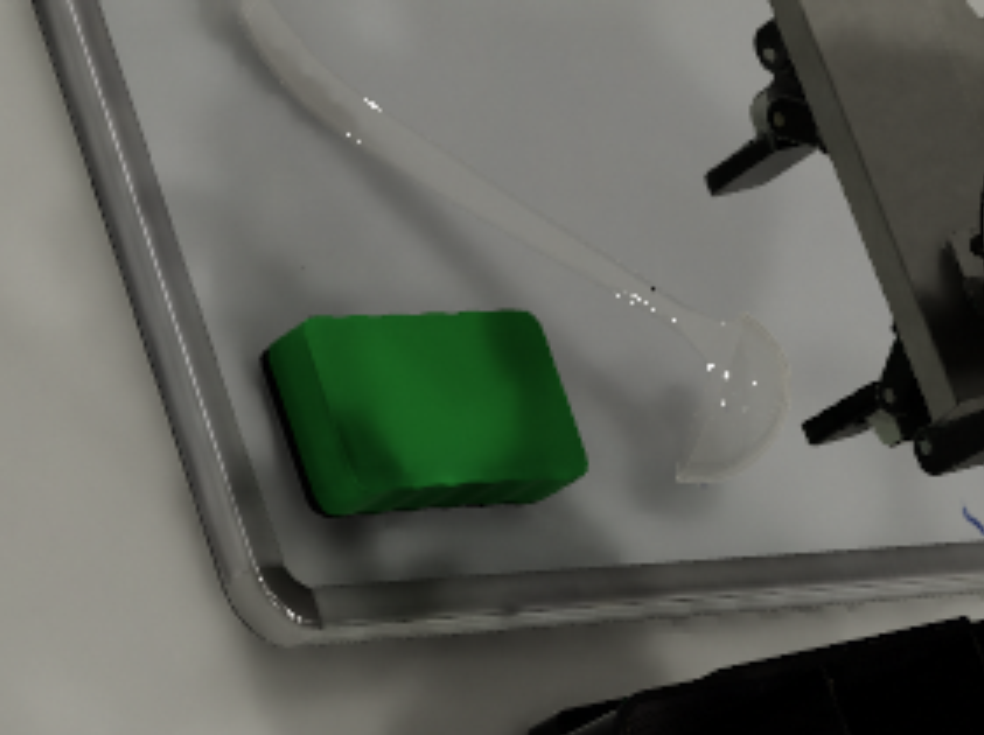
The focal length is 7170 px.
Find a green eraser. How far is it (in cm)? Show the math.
Location: (358, 418)
Edges: (416, 315), (430, 507)
Apparent span = sqrt((430 - 416)**2 + (507 - 315)**2) = 193 px
Real span ~ 5.8 cm
Depth = focal length * real span / apparent span = 7170 * 5.8 / 193 = 215.5 cm
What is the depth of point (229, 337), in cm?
209.1
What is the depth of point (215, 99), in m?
2.127
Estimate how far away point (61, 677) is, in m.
2.006
